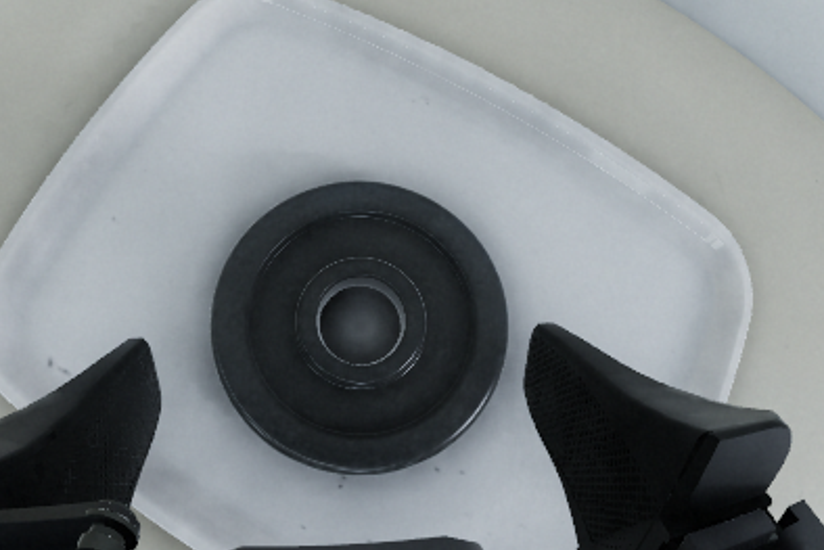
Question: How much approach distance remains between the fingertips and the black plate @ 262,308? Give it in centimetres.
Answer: About 2.9 cm

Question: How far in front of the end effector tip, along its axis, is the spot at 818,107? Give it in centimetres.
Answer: About 10.4 cm

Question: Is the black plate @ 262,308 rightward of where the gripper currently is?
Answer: No

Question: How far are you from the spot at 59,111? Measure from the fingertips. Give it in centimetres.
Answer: About 16.8 cm

